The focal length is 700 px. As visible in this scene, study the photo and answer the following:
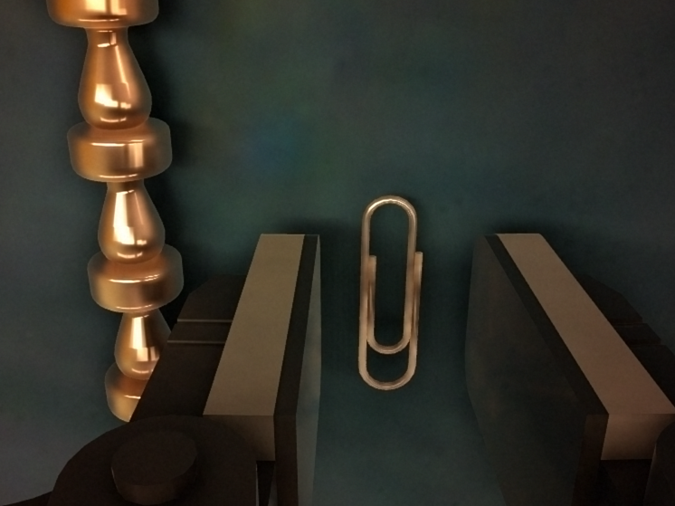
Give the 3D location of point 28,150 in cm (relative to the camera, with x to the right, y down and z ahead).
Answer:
(-3.8, -1.2, 8.5)

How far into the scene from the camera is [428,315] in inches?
3.74

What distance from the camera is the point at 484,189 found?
0.288ft

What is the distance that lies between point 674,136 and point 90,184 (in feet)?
0.24

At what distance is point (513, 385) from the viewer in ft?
0.22

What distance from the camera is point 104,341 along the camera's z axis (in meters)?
0.10

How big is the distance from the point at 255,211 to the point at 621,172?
46mm

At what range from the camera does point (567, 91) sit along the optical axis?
83 mm

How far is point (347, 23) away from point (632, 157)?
3.9 cm

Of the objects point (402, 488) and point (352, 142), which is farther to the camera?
point (402, 488)

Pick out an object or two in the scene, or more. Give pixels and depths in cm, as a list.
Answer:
- paper clip (369, 298): 9.1 cm
- beaded rod (136, 284): 8.0 cm

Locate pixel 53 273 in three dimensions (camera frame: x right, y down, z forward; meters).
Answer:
(-0.037, 0.003, 0.092)

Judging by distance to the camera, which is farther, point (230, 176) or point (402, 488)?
point (402, 488)

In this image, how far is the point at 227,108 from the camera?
83 mm

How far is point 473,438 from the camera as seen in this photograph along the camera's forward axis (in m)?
0.10

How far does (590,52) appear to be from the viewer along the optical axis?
81 millimetres
